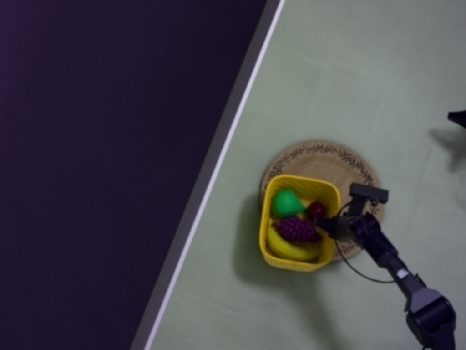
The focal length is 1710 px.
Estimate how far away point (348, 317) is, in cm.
417.9
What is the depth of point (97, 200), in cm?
492.8
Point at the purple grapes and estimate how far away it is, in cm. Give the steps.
Position in the image: (304, 232)
Edge pixels: (296, 241), (298, 217)
Apparent span = sqrt((298 - 296)^2 + (241 - 217)^2) = 24 px
Actual span: about 5.9 cm
Depth = focal length * actual span / apparent span = 1710 * 5.9 / 24 = 420.4 cm
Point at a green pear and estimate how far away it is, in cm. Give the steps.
Position in the image: (283, 198)
Edge pixels: (275, 193), (294, 215)
Apparent span = sqrt((294 - 275)^2 + (215 - 193)^2) = 29 px
Actual span: about 7.1 cm
Depth = focal length * actual span / apparent span = 1710 * 7.1 / 29 = 418.7 cm
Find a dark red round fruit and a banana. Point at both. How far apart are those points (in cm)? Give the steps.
Dark red round fruit: pixel (311, 213), depth: about 415.1 cm
Banana: pixel (296, 251), depth: about 411.6 cm
Difference across the image: about 10.1 cm
Depth difference = 415.1 - 411.6 = 3.5 cm
Straight-line distance = sqrt(difference across the image^2 + depth difference^2) = sqrt(10.1^2 + 3.5^2) = 10.7 cm
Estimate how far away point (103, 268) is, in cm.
487.1
